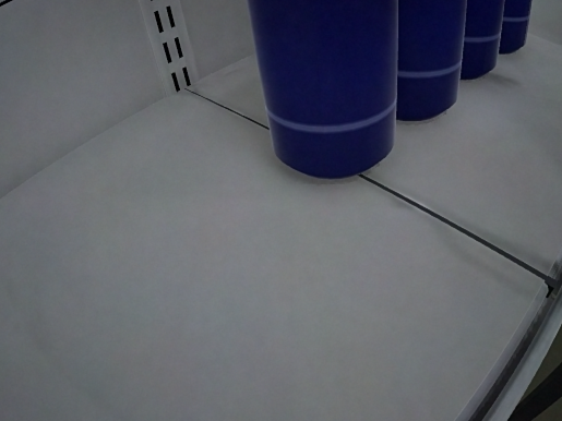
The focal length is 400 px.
range to the spot at pixel (335, 27):
5.3 in
the spot at pixel (374, 127) depth from viewpoint:
6.7 in
camera range to the spot at pixel (439, 73):
7.6 in
distance from camera to the spot at pixel (375, 137):
6.9 in
real distance the spot at pixel (439, 73) to the spot at pixel (374, 127):
2.4 in
